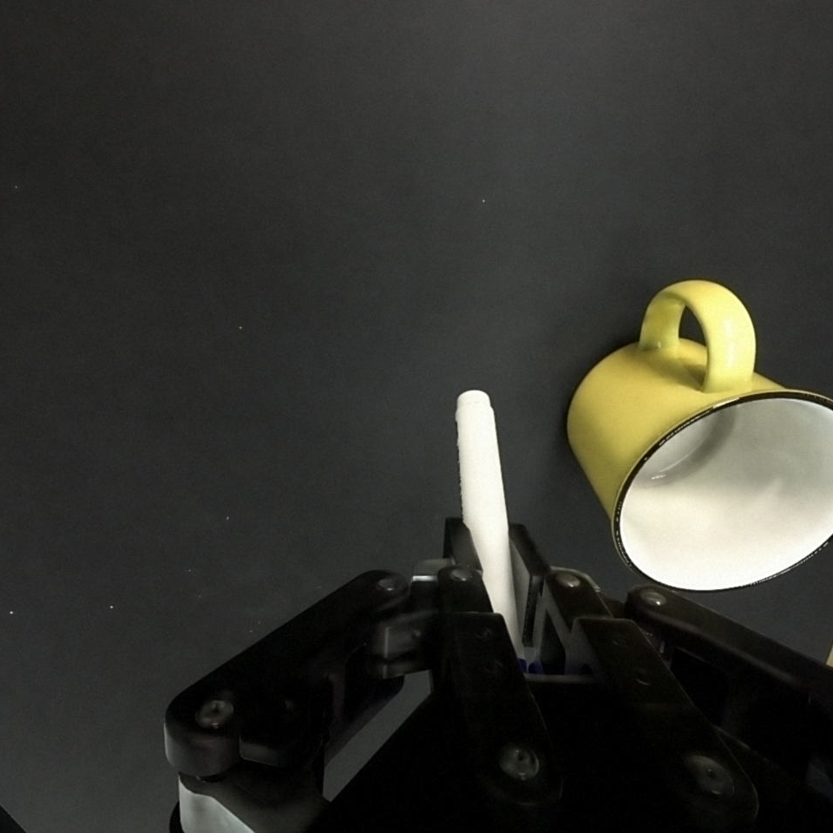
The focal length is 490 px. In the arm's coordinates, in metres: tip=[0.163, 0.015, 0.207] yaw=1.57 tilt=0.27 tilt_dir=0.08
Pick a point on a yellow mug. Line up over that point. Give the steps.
Yellow mug: at (675, 490)
Spot straight below the gripper: (448, 405)
Gap right in the image ≈ 0.123 m
Gap up in the image ≈ -0.034 m
Image right, in the arm's axes = (cos(yaw), sin(yaw)) = (cos(1.57), sin(1.57)) = (0.001, 1.000)
Image up, in the arm's axes = (-sin(yaw), cos(yaw)) = (-1.000, 0.001)
Move = gap right * image right + gap up * image up = 0.123 * (0.001, 1.000) + (-0.034) * (-1.000, 0.001) = (0.034, 0.123) m
New position = tip + move = (0.163, 0.015) + (0.034, 0.123) = (0.197, 0.138) m
Distance to move = sqrt(0.034^2 + 0.123^2) = 0.128 m
Lined up before the move (within 0.02 m)? 0.128 >= 0.02, so no
